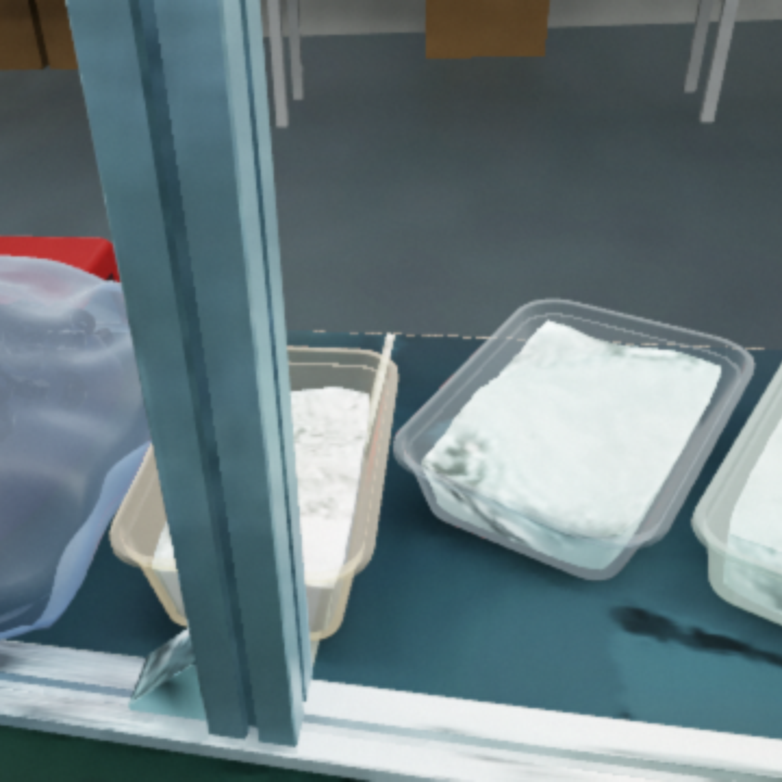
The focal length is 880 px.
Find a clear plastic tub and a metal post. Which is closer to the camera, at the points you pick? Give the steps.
Clear plastic tub: pixel (509, 526), depth ≈ 45.9 cm
Metal post: pixel (231, 468), depth ≈ 29.8 cm
Comparison: 29.8 < 45.9
Closer: metal post
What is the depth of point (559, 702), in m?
0.399
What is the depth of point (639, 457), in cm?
48.0
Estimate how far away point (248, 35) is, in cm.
23.8
